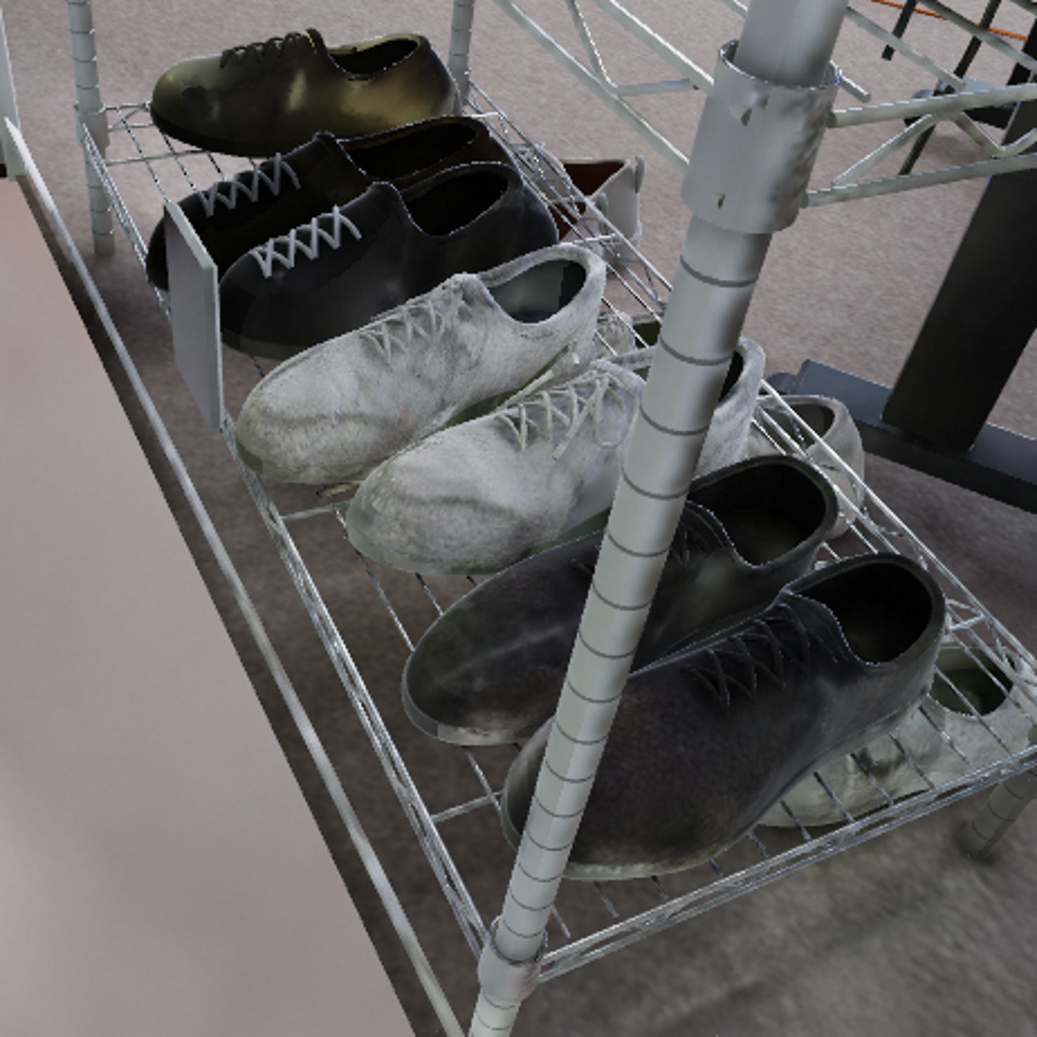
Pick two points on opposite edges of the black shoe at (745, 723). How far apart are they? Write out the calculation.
Physical size: about 9.3 cm
Endpoints: (692, 644), (790, 790)
Size in pixels = sqrt((790 - 692)^2 + (790 - 644)^2) = 176 px
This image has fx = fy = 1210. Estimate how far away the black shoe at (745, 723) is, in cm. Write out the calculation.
Depth = focal length * physical size / size in pixels = 1210 * 9.3 / 176 = 63.9 cm
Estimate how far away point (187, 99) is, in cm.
107.0
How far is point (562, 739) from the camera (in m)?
0.458
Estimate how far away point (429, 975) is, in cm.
66.7
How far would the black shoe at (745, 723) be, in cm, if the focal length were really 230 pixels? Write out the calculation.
Depth = focal length * physical size / size in pixels = 230 * 9.3 / 176 = 12.2 cm
